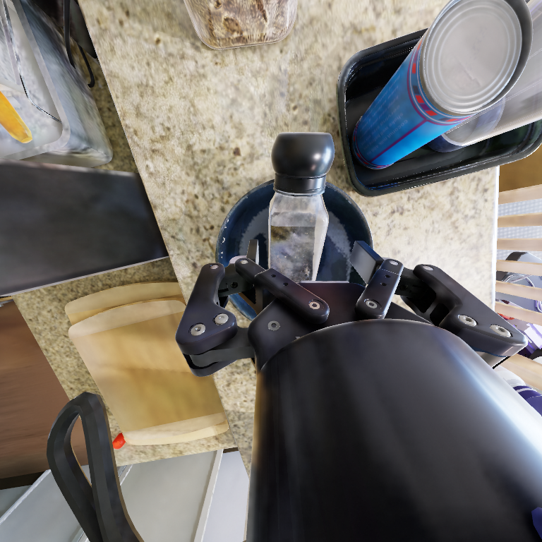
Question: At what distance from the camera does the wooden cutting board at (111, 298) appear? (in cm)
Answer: About 38.7 centimeters.

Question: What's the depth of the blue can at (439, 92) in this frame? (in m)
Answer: About 0.126 meters.

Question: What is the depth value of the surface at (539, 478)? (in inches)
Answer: About 0.9 inches.

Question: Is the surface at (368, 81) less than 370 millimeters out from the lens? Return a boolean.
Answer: True

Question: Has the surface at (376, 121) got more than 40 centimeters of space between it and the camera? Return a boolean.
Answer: False

